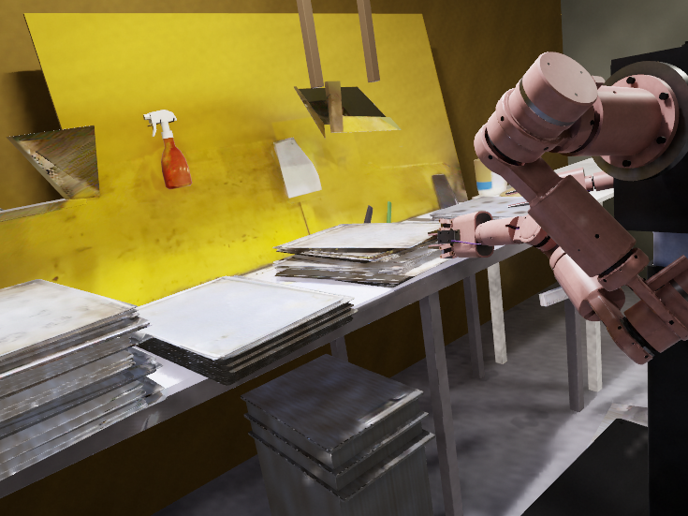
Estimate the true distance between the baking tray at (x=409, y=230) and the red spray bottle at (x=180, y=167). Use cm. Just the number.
67.0
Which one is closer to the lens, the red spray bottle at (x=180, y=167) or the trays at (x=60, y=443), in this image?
trays
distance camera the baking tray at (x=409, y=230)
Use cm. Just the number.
152.5
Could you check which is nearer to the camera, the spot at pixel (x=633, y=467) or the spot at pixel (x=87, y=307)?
spot at pixel (x=87, y=307)
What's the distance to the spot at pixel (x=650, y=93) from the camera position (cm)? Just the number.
72.1
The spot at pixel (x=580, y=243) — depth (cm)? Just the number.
66.7
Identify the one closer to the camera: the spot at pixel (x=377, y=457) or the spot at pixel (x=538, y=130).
spot at pixel (x=538, y=130)
